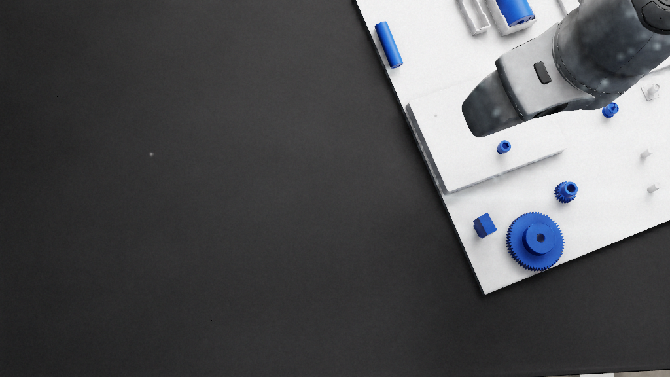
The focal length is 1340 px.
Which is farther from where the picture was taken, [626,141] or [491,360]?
[626,141]

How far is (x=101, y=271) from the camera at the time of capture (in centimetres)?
130.0

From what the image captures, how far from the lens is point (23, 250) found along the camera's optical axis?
128.7 centimetres

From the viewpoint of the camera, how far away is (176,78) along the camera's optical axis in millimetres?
1373

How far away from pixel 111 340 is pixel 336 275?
0.772ft

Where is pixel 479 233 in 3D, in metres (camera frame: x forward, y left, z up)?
(1.390, -0.151, -0.047)

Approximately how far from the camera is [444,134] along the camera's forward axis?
1408mm

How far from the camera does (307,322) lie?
1336mm

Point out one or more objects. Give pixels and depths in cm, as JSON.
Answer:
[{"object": "blue cylinder", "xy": [379, 27], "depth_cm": 142.4}, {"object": "blue rectangular block", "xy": [483, 229], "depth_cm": 137.7}]

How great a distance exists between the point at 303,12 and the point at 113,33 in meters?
0.20

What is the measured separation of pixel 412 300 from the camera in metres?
1.37

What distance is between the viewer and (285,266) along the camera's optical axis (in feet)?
4.42

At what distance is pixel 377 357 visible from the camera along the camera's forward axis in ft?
4.41

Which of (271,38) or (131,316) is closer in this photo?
(131,316)

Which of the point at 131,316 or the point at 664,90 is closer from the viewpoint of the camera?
the point at 131,316

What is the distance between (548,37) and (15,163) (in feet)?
1.73

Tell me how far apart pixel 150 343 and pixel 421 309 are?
0.28 m

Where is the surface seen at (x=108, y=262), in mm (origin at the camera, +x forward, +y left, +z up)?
(1304, 221, -72)
